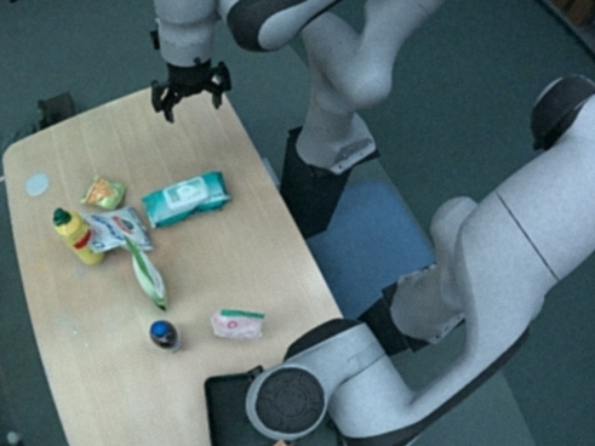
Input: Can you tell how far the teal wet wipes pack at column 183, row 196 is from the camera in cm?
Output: 98.1 centimetres
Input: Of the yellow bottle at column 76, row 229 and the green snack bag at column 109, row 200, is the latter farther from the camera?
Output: yep
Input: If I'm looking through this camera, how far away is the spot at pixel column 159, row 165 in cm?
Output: 107.6 centimetres
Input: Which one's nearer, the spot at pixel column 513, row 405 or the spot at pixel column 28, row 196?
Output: the spot at pixel column 28, row 196
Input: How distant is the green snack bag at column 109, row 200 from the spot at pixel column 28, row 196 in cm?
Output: 27.5 centimetres
